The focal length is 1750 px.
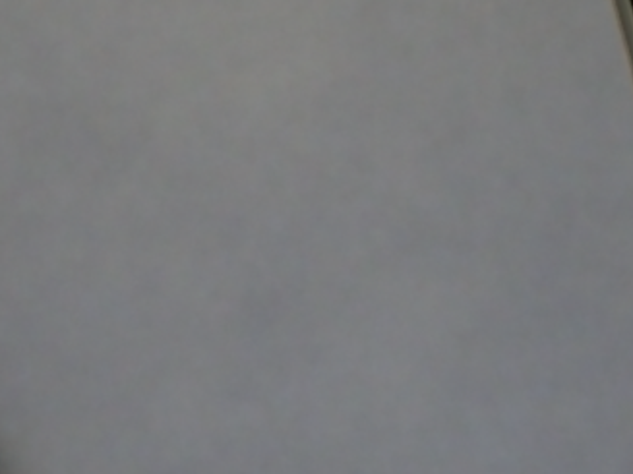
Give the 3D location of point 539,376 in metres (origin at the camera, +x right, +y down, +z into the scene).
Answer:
(0.035, 0.022, 0.274)

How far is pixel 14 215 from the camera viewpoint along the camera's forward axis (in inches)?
10.59

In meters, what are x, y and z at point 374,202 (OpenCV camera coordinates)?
(0.009, -0.005, 0.270)

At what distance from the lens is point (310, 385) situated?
0.895ft

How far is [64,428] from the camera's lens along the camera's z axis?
272 mm

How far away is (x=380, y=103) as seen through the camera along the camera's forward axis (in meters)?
0.269

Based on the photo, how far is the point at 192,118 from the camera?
0.268 metres

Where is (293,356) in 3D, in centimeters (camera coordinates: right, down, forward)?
(-0.4, 1.9, 27.2)

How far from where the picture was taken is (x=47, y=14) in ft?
0.874

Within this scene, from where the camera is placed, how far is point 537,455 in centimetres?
27.5

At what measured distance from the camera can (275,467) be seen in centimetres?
27.4

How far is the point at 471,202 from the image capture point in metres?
0.271
